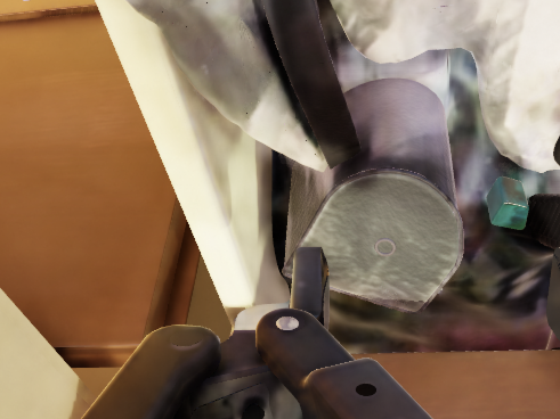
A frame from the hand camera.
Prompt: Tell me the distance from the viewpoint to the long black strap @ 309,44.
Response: Around 6.5 in.

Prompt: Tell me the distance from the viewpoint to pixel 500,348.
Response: Around 13.0 in.

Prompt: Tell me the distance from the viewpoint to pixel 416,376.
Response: Around 7.8 in.

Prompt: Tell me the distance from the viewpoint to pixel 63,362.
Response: Around 8.7 in.

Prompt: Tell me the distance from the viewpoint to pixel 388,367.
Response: Around 8.0 in.

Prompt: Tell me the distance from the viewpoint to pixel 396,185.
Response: Around 8.0 in.

